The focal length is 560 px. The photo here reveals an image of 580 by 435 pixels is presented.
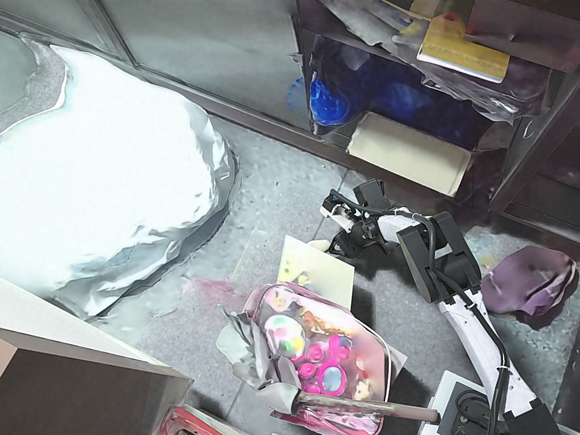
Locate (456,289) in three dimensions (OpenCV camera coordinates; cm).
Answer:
(25.6, 11.1, 85.8)

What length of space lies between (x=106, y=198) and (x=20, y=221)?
25.6 cm

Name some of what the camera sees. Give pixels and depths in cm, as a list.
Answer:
- grey cloth (242, 340): 106.3 cm
- long narrow bar (355, 407): 99.3 cm
- purple cloth (536, 276): 125.2 cm
- pink clear bag (326, 362): 106.0 cm

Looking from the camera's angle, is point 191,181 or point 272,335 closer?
point 272,335

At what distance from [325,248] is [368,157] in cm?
27.6

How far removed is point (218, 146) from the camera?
1.393 meters

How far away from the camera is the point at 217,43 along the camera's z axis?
118.6cm

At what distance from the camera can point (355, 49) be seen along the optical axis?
1214 millimetres

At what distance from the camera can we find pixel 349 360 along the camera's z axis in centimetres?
105.5

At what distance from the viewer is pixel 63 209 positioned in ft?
4.300

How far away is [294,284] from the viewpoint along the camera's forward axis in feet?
3.752

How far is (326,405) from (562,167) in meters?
0.727

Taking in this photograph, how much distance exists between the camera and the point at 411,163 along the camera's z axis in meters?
1.201

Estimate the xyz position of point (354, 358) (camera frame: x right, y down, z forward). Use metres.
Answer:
(0.122, 0.267, 1.056)

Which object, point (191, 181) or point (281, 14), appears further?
point (191, 181)

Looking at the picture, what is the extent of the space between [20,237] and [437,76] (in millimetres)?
1032

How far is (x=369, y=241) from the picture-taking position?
4.044 ft

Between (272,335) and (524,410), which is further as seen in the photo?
(272,335)
